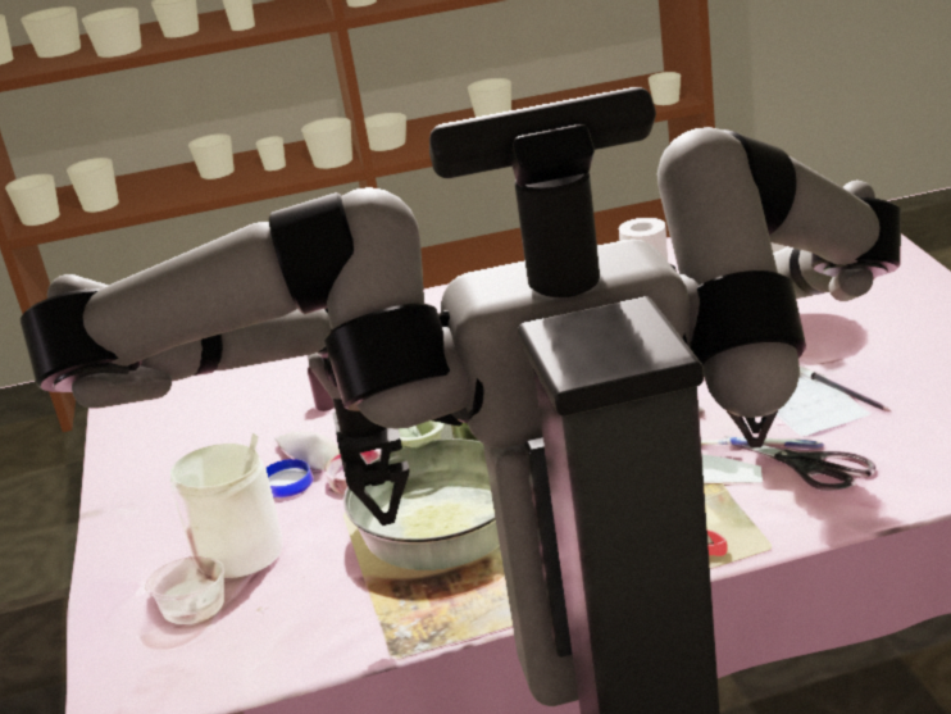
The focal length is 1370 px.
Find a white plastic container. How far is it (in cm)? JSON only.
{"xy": [242, 495], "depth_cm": 167.7}
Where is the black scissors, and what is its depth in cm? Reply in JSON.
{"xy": [804, 463], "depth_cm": 178.3}
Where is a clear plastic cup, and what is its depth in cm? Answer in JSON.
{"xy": [173, 592], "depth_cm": 169.0}
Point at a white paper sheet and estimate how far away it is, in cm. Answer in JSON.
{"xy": [714, 464], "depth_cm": 180.5}
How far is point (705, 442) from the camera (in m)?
1.854
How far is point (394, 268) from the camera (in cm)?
110.0
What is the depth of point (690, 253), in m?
1.152
